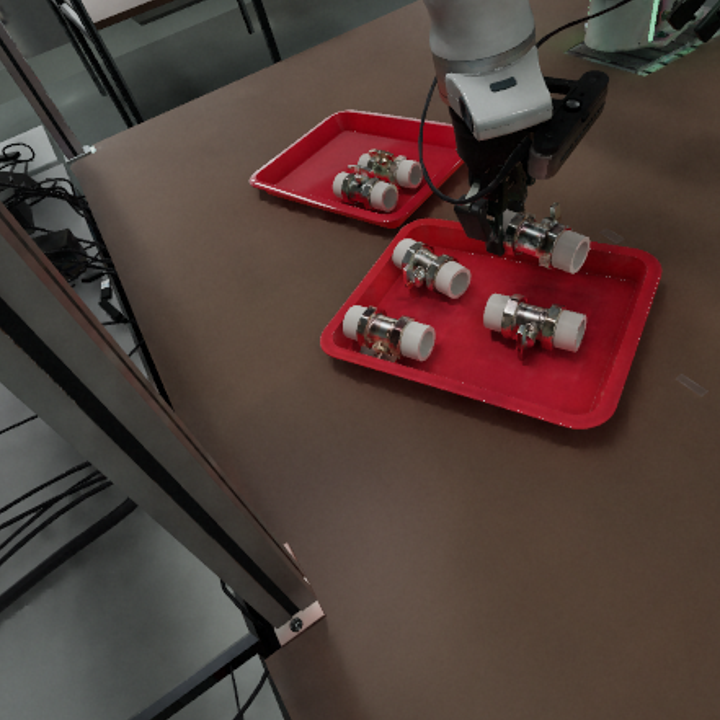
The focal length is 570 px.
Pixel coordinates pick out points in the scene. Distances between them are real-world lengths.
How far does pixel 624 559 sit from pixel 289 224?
2.197ft

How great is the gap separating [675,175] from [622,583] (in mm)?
575

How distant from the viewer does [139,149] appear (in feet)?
4.096

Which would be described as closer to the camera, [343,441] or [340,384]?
[343,441]

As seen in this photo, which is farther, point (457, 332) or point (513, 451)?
point (457, 332)

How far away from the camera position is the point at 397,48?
129.4cm

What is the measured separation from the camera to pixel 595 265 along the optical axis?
25.97 inches

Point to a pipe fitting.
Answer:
(364, 191)

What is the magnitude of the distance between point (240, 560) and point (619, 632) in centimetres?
28.5

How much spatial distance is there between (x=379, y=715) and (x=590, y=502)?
0.240m

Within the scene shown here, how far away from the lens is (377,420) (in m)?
0.613

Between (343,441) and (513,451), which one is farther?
(343,441)

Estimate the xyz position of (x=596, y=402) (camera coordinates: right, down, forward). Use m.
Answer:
(0.228, 0.040, 0.538)

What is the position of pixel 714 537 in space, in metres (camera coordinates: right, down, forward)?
(0.286, 0.142, 0.452)

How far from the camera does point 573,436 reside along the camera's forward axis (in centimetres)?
54.1

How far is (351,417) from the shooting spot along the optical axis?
0.624m

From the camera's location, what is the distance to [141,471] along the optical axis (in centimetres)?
31.8

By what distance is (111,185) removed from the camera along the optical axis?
1.159 meters
